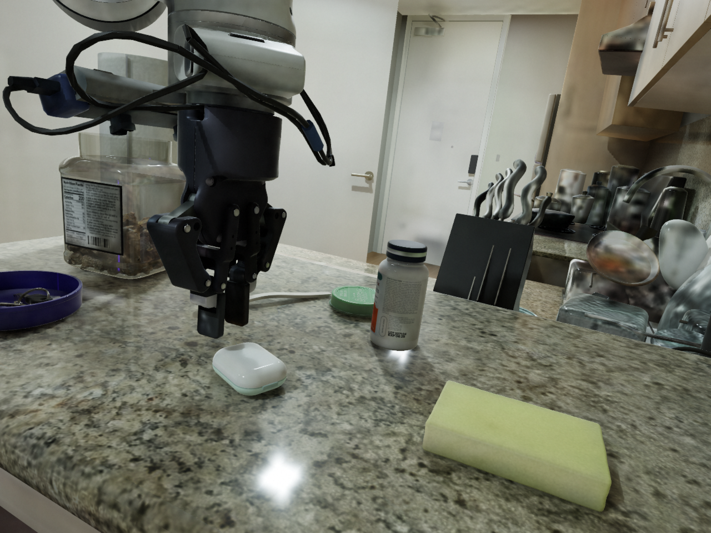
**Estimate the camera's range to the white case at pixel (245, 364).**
347 mm

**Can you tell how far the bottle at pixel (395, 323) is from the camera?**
441 mm

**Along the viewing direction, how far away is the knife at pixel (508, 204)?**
739 mm

